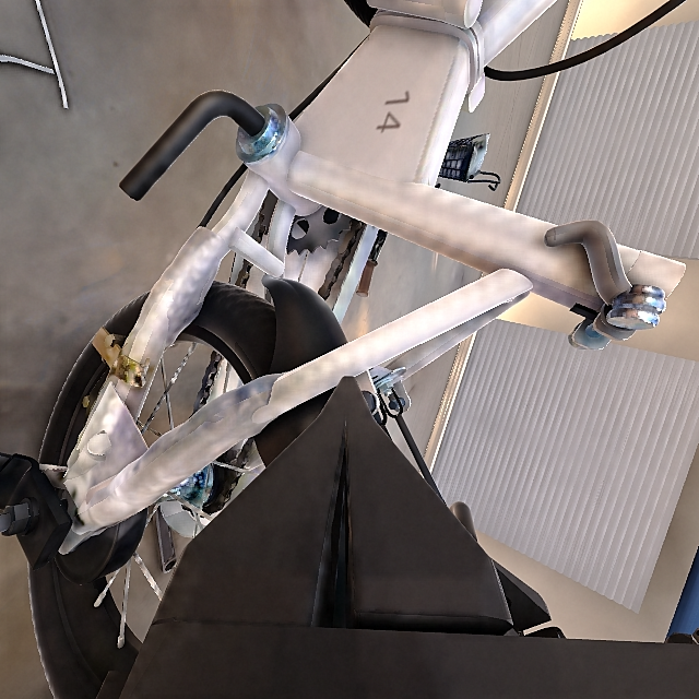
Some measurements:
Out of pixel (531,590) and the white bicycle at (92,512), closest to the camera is the white bicycle at (92,512).
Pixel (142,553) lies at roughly 43.2cm from the camera.
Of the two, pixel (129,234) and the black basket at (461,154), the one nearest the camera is pixel (129,234).
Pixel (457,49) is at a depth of 16.8cm.
